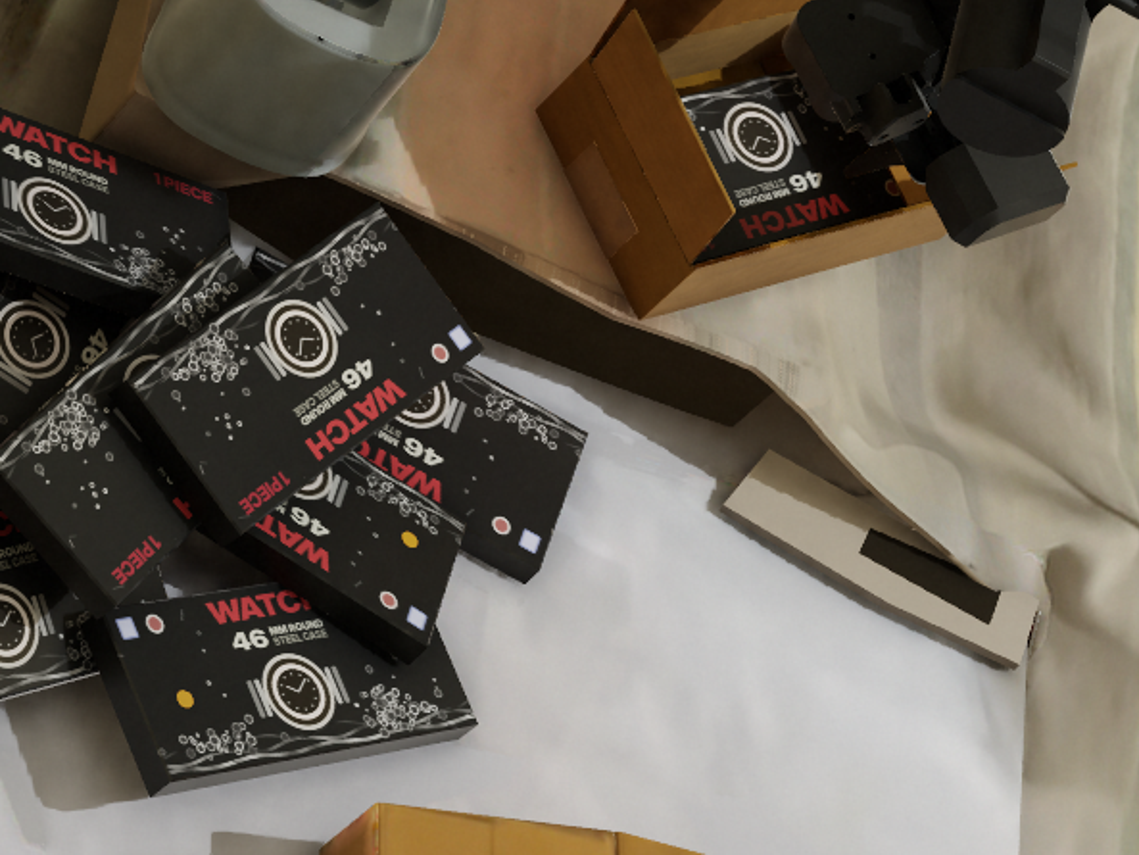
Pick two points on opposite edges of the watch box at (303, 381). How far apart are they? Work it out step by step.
True size ≈ 8.3 cm
Endpoints: (242, 298), (353, 449)
Size in the image = sqrt((353 - 242)^2 + (449 - 298)^2) = 187 px
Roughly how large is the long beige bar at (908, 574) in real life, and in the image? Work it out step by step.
True size ≈ 15.6 cm
Endpoints: (743, 482), (1027, 641)
Size in the image = sqrt((1027 - 743)^2 + (641 - 482)^2) = 325 px
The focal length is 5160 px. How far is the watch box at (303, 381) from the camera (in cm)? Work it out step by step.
Depth = focal length * true size / size in the image = 5160 * 8.3 / 187 = 229.0 cm
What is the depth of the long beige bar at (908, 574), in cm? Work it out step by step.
Depth = focal length * true size / size in the image = 5160 * 15.6 / 325 = 247.7 cm
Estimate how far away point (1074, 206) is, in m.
2.554
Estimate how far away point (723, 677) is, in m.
2.423
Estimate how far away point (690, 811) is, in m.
2.383
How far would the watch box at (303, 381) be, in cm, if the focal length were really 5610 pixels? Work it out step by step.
Depth = focal length * true size / size in the image = 5610 * 8.3 / 187 = 249.0 cm
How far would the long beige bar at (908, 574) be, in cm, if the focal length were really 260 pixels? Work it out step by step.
Depth = focal length * true size / size in the image = 260 * 15.6 / 325 = 12.5 cm
